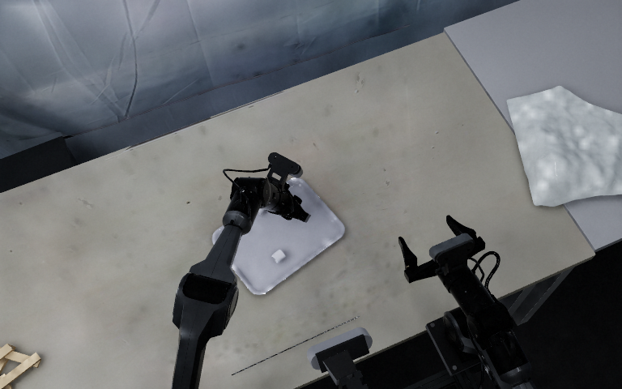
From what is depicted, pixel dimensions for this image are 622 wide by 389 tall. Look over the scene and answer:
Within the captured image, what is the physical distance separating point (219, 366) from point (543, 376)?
117.1cm

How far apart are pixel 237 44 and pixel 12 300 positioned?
802 mm

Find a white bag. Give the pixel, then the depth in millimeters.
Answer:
(575,132), 1601 millimeters

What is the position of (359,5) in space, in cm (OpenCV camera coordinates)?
(12.7, -49.2, 176.6)

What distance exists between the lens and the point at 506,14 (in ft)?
5.993

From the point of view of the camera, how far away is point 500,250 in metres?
1.515

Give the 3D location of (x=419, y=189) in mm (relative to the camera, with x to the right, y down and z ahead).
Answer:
(255, -12, 1591)

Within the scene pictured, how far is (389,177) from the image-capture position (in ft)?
5.271

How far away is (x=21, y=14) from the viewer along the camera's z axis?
1397mm

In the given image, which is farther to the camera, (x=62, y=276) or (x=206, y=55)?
(x=206, y=55)

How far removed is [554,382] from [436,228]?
88.6 centimetres

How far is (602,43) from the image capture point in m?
1.775

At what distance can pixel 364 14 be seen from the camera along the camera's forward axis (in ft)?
5.913

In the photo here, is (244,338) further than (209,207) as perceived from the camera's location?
No

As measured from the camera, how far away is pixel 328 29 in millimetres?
1786

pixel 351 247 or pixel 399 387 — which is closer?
pixel 351 247

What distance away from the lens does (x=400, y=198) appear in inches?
62.25

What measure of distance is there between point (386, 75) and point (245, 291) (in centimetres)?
67.1
